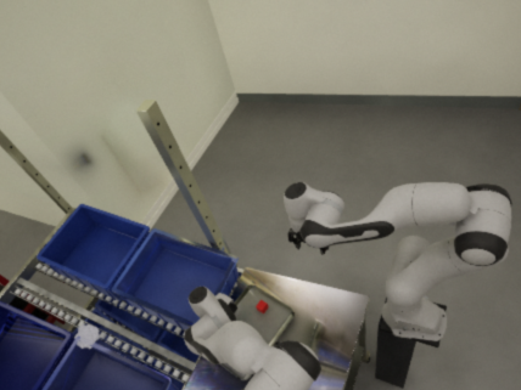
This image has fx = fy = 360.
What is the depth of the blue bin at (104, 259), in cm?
182.8
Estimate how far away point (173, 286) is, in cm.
177.6
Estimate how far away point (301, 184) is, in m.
1.11
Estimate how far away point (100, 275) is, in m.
1.89
